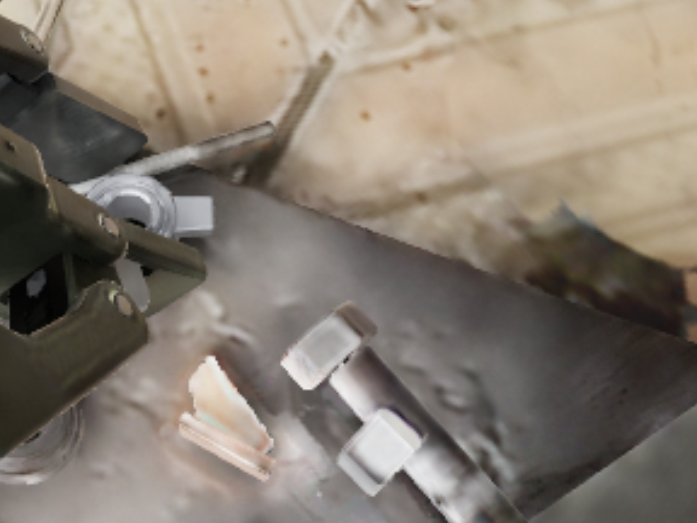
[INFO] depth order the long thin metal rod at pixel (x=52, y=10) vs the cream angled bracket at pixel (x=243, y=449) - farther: the long thin metal rod
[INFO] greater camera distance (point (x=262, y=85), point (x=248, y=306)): point (x=262, y=85)
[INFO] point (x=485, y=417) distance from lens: 8.9 inches
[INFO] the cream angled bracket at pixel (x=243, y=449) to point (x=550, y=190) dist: 4.6 inches
